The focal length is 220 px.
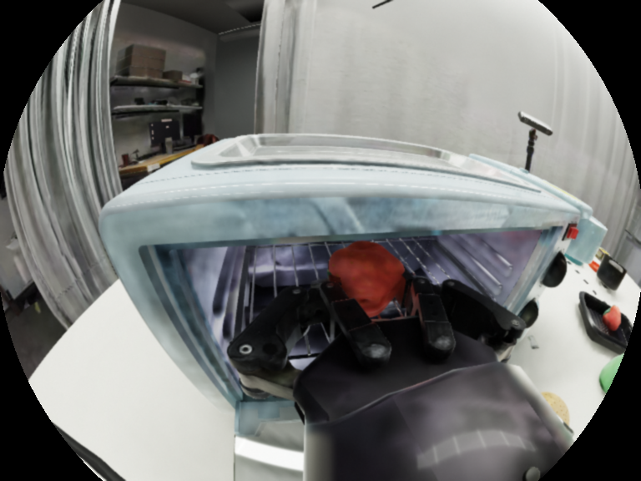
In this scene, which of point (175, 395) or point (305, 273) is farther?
point (305, 273)

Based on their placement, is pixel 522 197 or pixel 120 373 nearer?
pixel 522 197

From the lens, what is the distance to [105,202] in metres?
0.99

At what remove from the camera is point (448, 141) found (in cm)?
84.7

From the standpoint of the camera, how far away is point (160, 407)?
0.14 m

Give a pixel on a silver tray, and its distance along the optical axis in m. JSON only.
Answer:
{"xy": [307, 150], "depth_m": 0.165}

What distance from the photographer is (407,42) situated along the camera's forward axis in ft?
2.15

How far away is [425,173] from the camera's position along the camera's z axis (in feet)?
0.26

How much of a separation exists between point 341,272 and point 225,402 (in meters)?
0.12

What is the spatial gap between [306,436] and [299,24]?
1.23m

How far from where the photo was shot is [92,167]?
81.2 centimetres

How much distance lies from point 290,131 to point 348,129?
270 mm

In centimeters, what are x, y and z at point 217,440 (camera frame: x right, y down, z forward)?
(-9.0, 17.5, 12.5)

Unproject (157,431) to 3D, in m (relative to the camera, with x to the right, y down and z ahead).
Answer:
(-0.153, 0.179, 0.113)

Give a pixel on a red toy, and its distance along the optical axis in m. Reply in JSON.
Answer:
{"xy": [377, 282], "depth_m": 0.129}

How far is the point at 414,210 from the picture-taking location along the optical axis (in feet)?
0.20

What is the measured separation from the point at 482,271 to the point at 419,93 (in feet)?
3.10

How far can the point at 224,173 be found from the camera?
63 millimetres

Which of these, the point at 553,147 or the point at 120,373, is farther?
the point at 553,147
